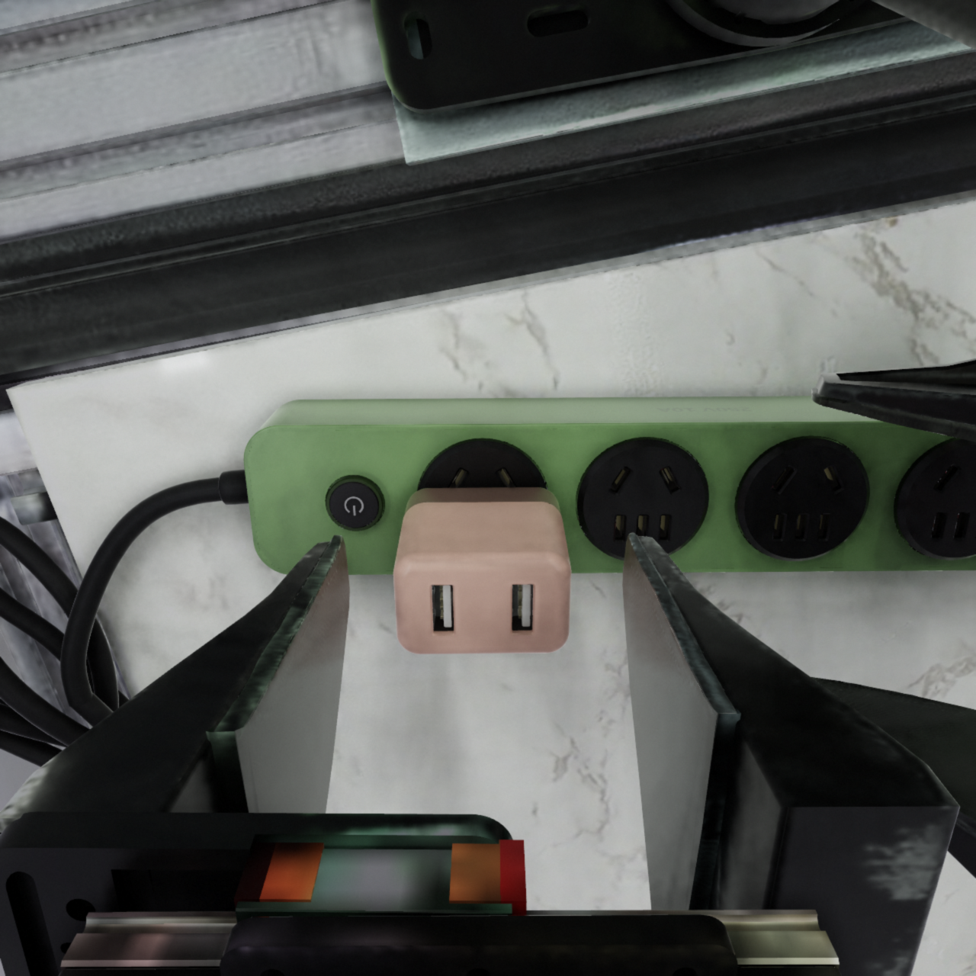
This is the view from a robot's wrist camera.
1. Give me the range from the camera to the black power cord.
Approximately 227 millimetres.
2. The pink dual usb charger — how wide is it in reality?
I'd say 39 millimetres.
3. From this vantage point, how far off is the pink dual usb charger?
I'd estimate 168 millimetres.
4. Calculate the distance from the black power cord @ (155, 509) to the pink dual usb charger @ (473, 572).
About 114 millimetres apart.
